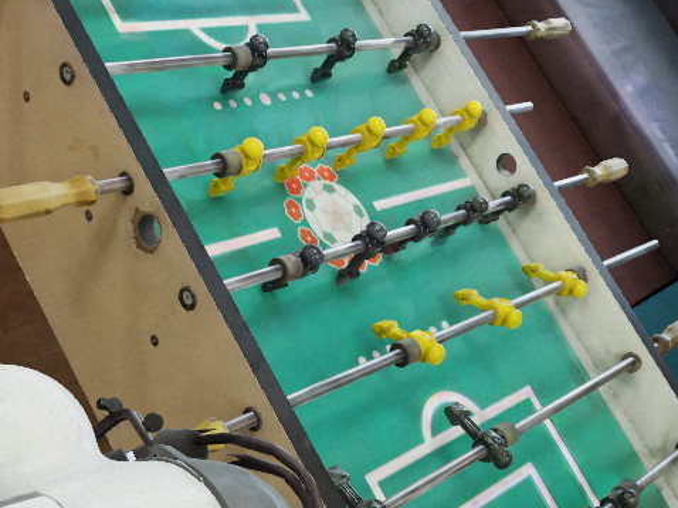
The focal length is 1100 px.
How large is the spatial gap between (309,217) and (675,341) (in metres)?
0.648

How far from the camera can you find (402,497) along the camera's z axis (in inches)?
48.51

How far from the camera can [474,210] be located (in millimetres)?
1583

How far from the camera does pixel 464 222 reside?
1.589 metres

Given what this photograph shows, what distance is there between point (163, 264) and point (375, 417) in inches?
13.82

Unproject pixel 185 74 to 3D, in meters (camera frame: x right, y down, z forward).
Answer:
(-0.209, -0.243, 1.498)

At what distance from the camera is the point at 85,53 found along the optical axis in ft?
4.089

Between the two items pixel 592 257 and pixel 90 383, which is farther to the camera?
pixel 592 257

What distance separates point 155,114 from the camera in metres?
1.425

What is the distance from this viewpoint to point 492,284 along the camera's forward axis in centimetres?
167.7

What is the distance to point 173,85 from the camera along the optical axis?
1473 mm

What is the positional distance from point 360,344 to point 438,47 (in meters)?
0.575

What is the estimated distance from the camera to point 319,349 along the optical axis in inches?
54.68

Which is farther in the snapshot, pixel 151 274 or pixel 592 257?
pixel 592 257

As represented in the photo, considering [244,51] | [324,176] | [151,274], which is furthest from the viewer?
[324,176]

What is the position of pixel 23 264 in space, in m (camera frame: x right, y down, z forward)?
(-0.401, 0.014, 1.402)

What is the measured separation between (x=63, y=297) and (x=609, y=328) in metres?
0.814
